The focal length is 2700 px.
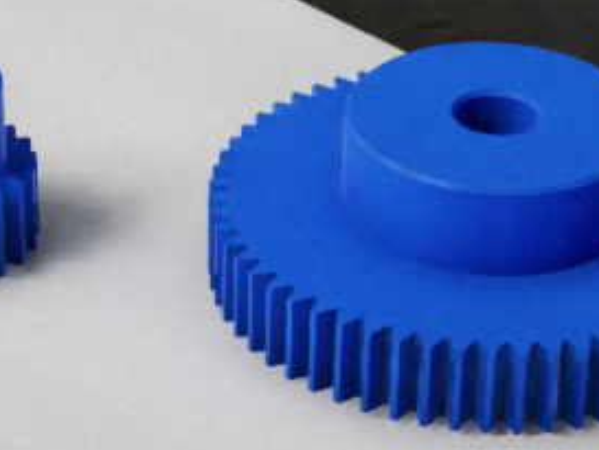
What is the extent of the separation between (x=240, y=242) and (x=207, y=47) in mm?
64

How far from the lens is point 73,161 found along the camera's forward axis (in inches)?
12.71

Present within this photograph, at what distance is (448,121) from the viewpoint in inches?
11.47

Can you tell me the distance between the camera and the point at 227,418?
27.9 cm

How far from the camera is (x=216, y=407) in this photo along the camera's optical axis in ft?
0.92

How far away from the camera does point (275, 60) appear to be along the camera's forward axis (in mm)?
345

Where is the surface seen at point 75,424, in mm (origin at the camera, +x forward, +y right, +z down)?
(278, -23, 20)

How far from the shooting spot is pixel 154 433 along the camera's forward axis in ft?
0.91

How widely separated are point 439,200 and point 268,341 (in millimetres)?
24

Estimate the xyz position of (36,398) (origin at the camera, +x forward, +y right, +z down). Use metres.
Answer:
(0.282, -0.027, 0.018)

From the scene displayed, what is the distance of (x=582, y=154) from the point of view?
286mm

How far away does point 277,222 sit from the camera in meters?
0.29

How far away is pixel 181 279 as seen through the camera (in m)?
0.30

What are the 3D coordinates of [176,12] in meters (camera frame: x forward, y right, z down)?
(0.356, -0.016, -0.028)
